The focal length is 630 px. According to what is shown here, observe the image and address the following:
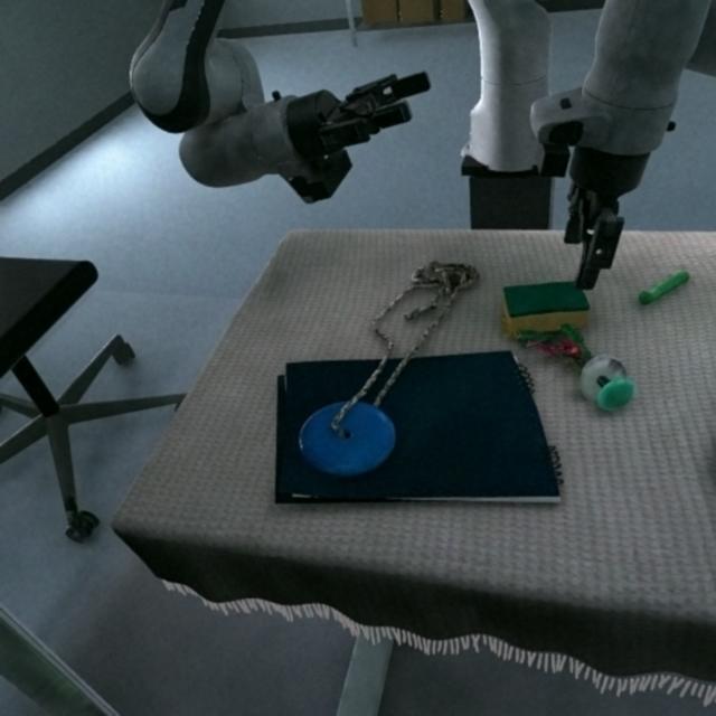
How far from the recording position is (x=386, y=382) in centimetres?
73.4

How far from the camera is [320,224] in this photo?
2.60 metres

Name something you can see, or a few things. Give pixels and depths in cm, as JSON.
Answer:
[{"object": "feathered shuttlecock toy", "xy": [602, 383], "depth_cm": 66.6}, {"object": "dark blue spiral notebook", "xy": [440, 407], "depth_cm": 69.5}, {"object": "blue disc", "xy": [377, 440], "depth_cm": 65.0}, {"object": "braided cord", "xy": [454, 266], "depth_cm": 89.5}, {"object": "office chair", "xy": [38, 280], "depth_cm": 155.2}]

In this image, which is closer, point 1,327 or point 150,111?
point 150,111

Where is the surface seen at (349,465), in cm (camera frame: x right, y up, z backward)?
(-0.8, -10.8, -62.9)

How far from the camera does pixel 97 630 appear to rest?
1384mm

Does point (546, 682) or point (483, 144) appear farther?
point (546, 682)

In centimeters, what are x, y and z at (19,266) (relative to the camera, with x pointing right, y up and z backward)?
(-87.2, 23.5, -161.9)

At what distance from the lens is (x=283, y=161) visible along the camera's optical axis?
787 millimetres

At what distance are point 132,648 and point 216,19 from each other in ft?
4.04

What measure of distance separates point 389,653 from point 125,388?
1.20 metres

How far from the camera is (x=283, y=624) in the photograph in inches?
52.41

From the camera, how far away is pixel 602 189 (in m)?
0.65

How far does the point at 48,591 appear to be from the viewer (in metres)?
1.48

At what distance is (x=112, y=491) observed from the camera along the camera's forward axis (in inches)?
66.11

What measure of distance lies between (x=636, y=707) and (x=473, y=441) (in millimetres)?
805

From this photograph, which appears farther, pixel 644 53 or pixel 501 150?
pixel 501 150

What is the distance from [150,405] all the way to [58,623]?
0.59 meters
